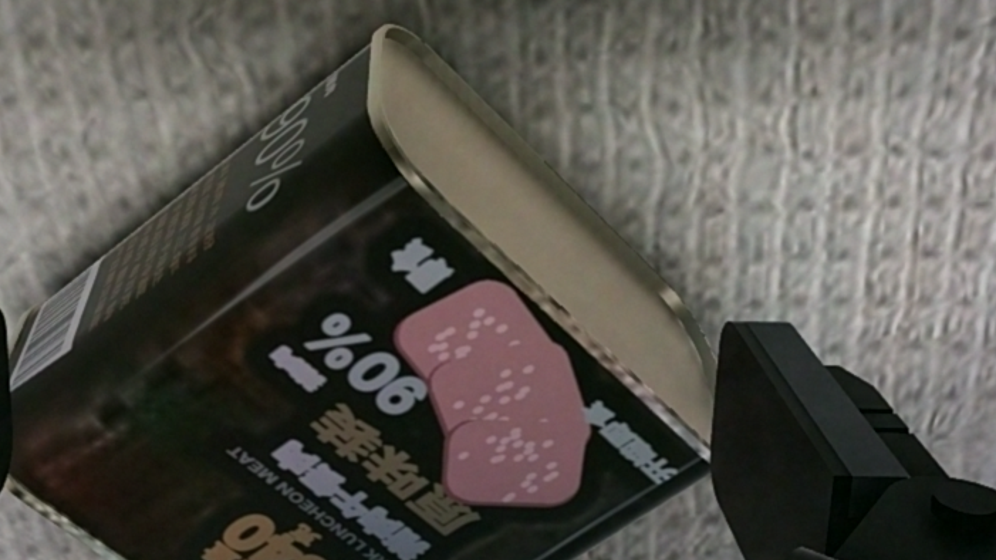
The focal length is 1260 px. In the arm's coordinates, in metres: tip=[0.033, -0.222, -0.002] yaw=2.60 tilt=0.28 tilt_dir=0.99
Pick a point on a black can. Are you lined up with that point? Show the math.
Black can: pixel (488, 418)
Where the gripper would land: (373, 203)
Error right in the picture ~ 0.018 m
Error up in the picture ~ -0.040 m
Picture right, in the arm's axes = (cos(yaw), sin(yaw)) = (cos(2.60), sin(2.60)) = (-0.857, 0.516)
Picture up, in the arm's axes = (-sin(yaw), cos(yaw)) = (-0.516, -0.857)
Move = error right * picture right + error up * picture up = 0.018 * (-0.857, 0.516) + (-0.040) * (-0.516, -0.857) = (0.005, 0.044) m
Goal = tip + move = (0.033, -0.222) + (0.005, 0.044) = (0.038, -0.178) m
Distance to move = sqrt(0.005**2 + 0.044**2) = 0.044 m
Lined up (within 0.02 m)? 0.044 >= 0.02, so no
